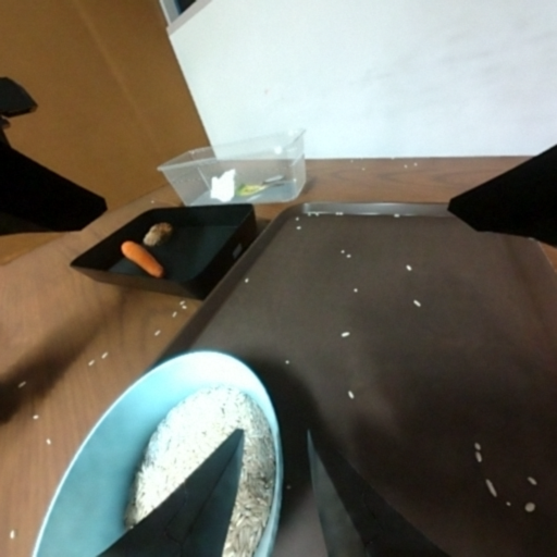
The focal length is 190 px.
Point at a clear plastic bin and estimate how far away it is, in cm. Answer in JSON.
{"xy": [269, 176], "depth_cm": 36.6}
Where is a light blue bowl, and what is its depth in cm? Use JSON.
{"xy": [114, 457], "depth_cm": 12.2}
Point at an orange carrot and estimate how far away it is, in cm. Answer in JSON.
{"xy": [133, 251], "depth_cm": 31.9}
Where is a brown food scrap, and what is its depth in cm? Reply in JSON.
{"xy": [156, 235], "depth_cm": 36.0}
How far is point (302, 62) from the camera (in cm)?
43.8
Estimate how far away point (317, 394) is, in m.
0.147
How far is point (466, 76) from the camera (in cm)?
31.8
